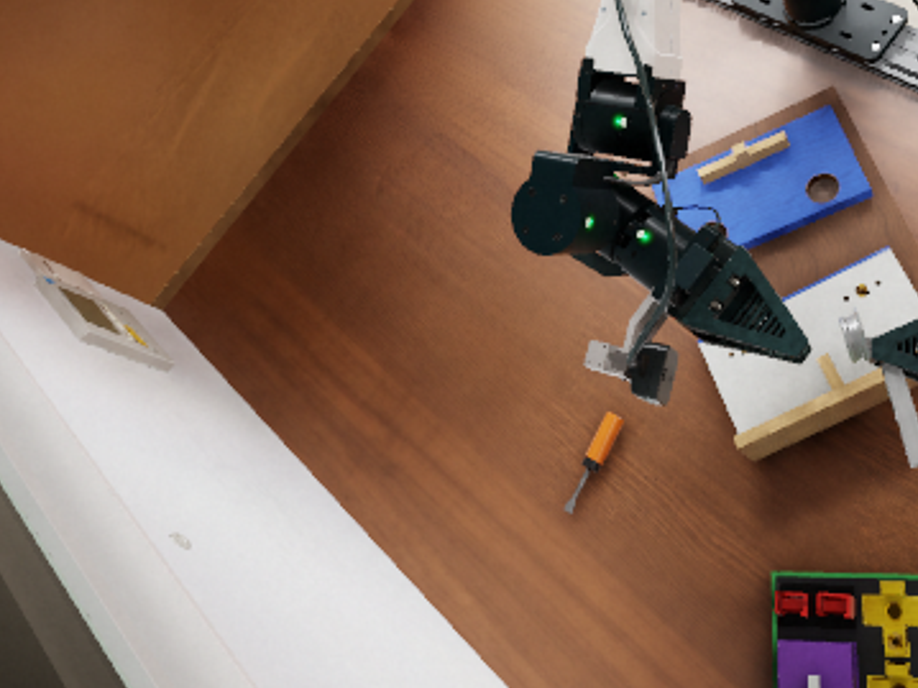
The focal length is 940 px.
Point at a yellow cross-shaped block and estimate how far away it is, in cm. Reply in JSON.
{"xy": [873, 615], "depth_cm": 81.0}
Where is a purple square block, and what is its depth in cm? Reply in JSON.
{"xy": [801, 673], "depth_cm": 80.3}
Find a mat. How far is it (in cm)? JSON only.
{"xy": [868, 236], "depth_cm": 95.6}
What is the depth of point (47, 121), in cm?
106.7
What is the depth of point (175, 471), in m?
0.842
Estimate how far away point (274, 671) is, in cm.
65.2
